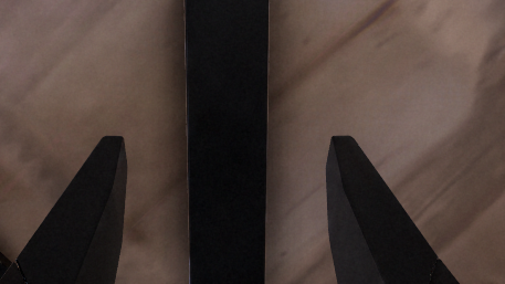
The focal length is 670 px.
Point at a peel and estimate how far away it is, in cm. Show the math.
Location: (242, 116)
Opposite edges: (185, 107), (268, 107)
Size in pixels = 268 − 185 = 83 px
Physical size ≈ 2.0 cm
Depth = focal length × physical size / size in pixels = 670 × 2.0 / 83 = 16.1 cm
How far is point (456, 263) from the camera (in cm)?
19.5
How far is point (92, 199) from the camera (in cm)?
11.5
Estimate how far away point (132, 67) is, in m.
0.180
